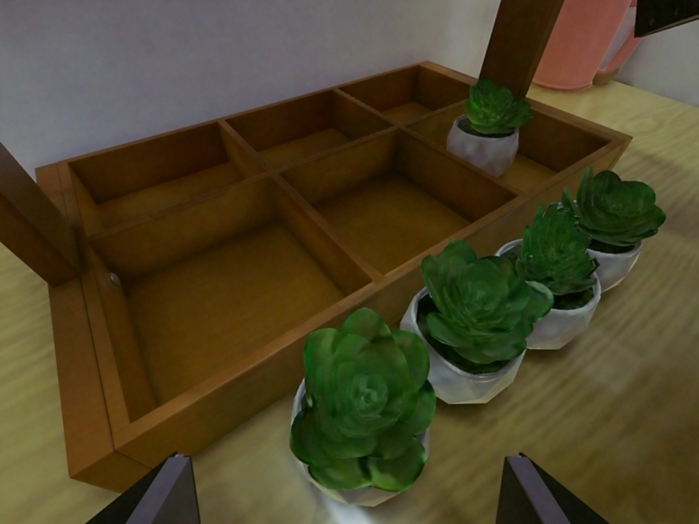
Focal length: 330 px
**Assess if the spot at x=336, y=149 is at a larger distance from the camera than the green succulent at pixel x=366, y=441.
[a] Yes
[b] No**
[a]

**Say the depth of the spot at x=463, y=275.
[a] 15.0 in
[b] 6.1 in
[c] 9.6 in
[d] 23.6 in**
[b]

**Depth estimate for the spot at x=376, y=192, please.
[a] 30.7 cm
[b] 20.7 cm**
[a]

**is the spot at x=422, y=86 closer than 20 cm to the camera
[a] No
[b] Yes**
[a]

